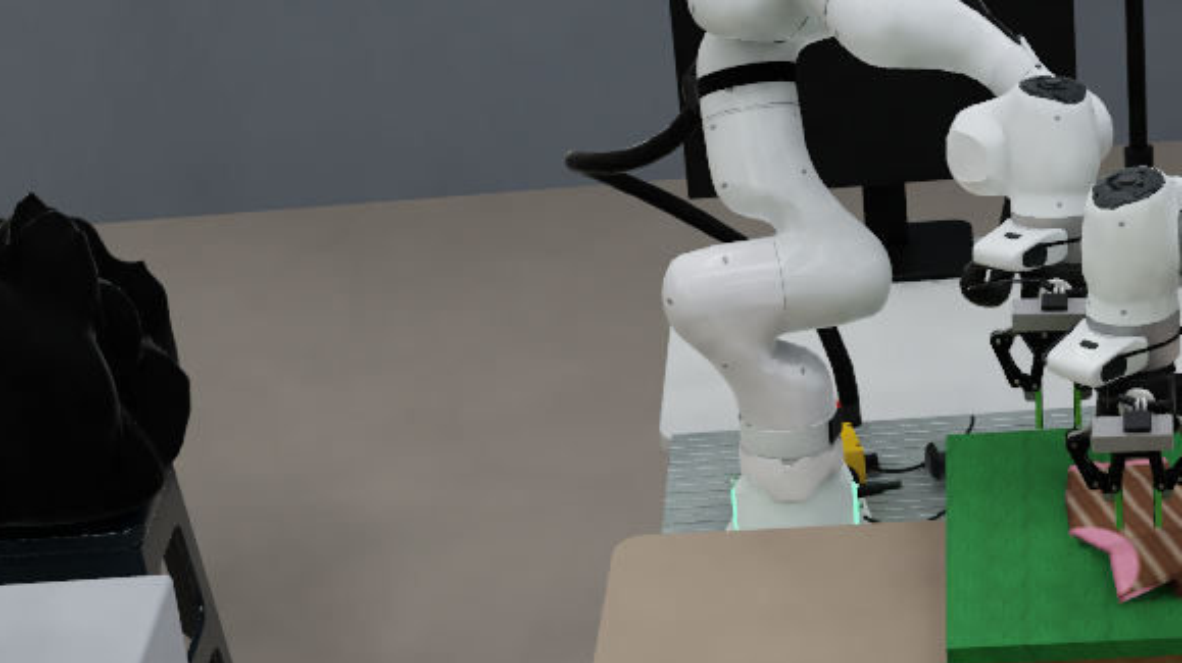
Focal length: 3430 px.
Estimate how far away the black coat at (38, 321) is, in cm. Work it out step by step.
Real size ≈ 47.5 cm
Opposite edges: (29, 191), (54, 523)
Size in pixels = sqrt((54 - 29)^2 + (523 - 191)^2) = 333 px
Depth = focal length * real size / size in pixels = 3430 * 47.5 / 333 = 489.3 cm
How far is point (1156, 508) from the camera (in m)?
3.339
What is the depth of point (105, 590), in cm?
478.5
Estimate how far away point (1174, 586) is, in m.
3.372
